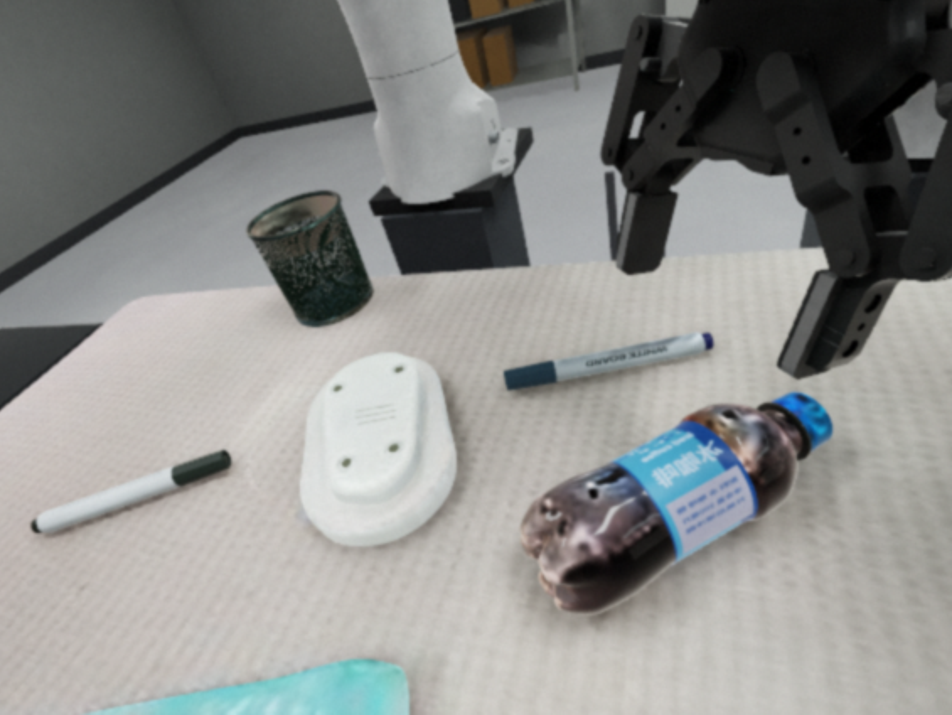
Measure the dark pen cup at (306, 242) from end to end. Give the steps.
Real span ~ 13.0 cm
Edge pixels: (285, 199), (345, 319)
Apparent span = sqrt((345 - 285)**2 + (319 - 199)**2) = 134 px
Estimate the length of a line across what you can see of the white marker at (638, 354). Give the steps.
Real span ~ 10.5 cm
Edge pixels: (556, 371), (712, 340)
Apparent span = sqrt((712 - 556)**2 + (371 - 340)**2) = 159 px
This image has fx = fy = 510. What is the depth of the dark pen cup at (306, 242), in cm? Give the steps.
Distance from the camera = focal length * real span / apparent span = 510 * 13.0 / 134 = 49.5 cm
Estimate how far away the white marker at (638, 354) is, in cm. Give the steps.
Distance from the camera = focal length * real span / apparent span = 510 * 10.5 / 159 = 33.7 cm
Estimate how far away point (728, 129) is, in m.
0.178
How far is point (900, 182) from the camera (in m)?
0.152
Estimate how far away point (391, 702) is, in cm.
22.4
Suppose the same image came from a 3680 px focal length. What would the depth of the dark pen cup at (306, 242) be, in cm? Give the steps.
Distance from the camera = focal length * real span / apparent span = 3680 * 13.0 / 134 = 357.0 cm
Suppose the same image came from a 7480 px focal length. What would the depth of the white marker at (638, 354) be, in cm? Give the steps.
Distance from the camera = focal length * real span / apparent span = 7480 * 10.5 / 159 = 494.0 cm
